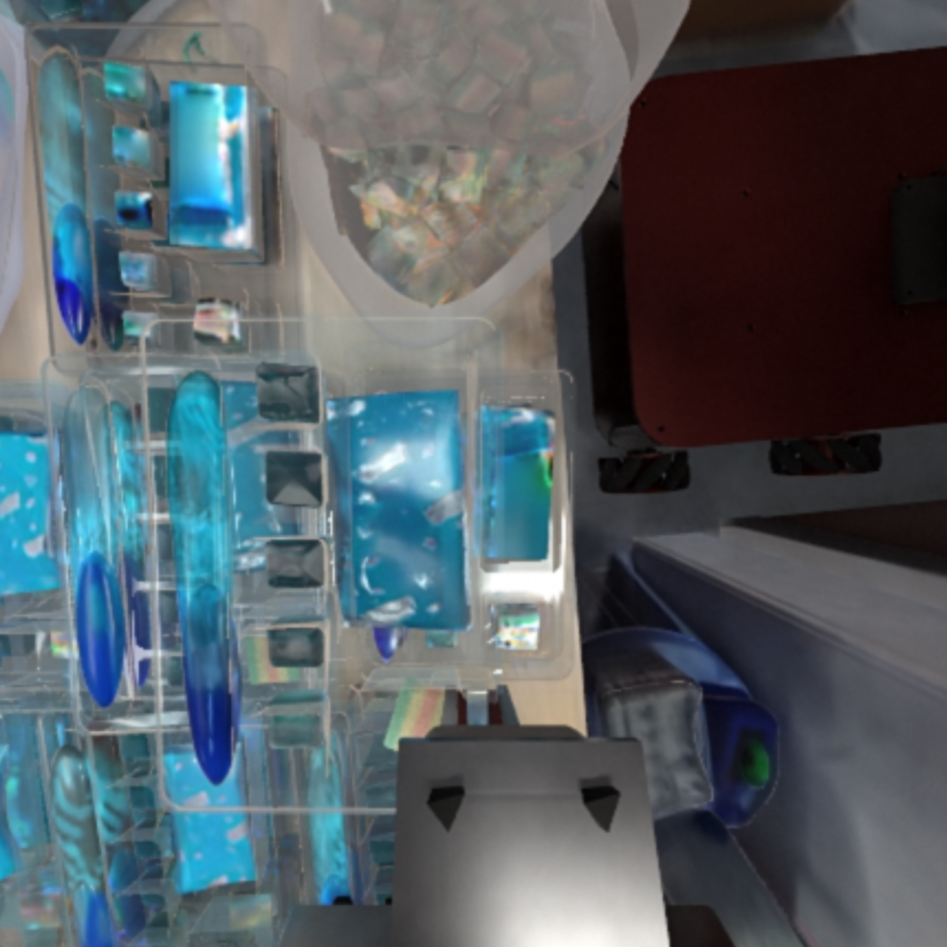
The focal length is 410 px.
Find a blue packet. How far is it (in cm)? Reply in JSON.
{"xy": [399, 490], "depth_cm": 12.9}
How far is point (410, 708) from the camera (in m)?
0.136
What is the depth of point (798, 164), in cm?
60.3
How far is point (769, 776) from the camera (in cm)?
49.7
